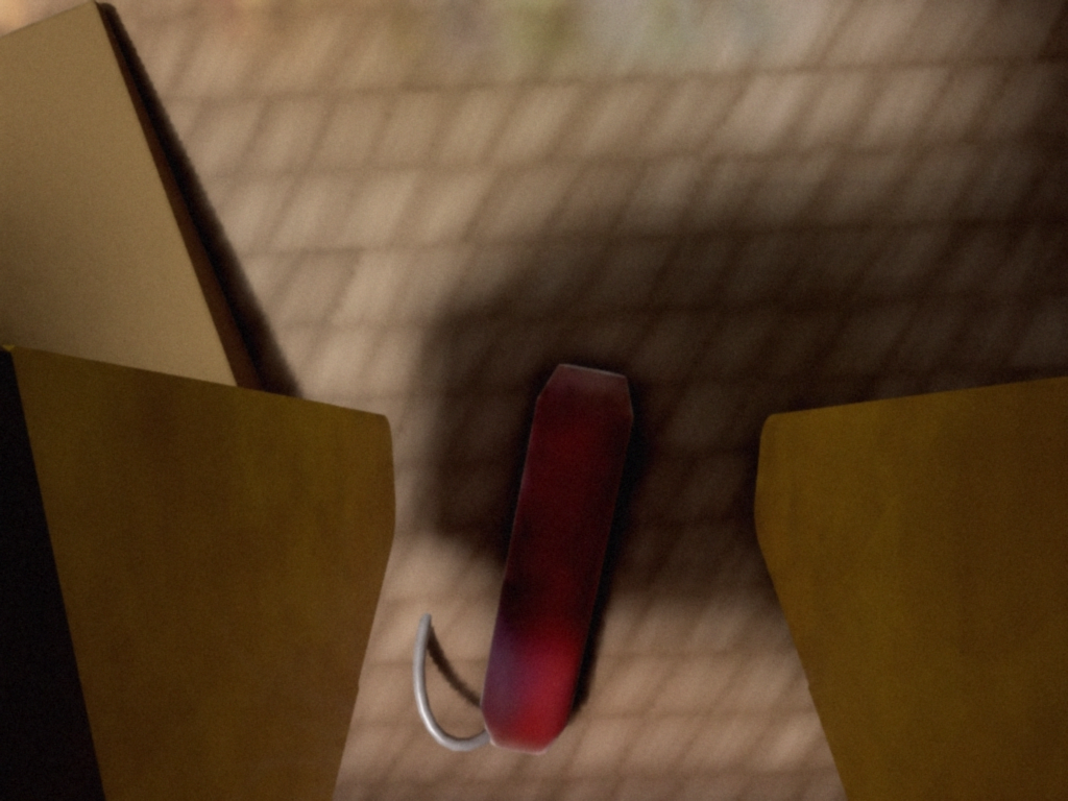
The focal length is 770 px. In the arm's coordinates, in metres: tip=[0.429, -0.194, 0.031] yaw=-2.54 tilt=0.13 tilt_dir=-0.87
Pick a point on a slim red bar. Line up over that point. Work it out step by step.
Slim red bar: at (540, 656)
Where the gripper would land: (573, 453)
Offset right in the image ≈ -0.004 m
Offset up in the image ≈ -0.029 m
Image right, in the arm's axes = (cos(yaw), sin(yaw)) = (cos(-2.54), sin(-2.54)) = (-0.824, -0.566)
Image up, in the arm's axes = (-sin(yaw), cos(yaw)) = (0.566, -0.824)
Move = offset right · image right + offset up · image up = -0.004 · (-0.824, -0.566) + (-0.029) · (0.566, -0.824) = (-0.013, 0.026) m
Goal = tip + move = (0.429, -0.194) + (-0.013, 0.026) = (0.416, -0.168) m
Length of the move = √((-0.013)² + 0.026²) = 0.029 m
Lined up before moving (within 0.02 m)? 0.029 ≥ 0.02, so no
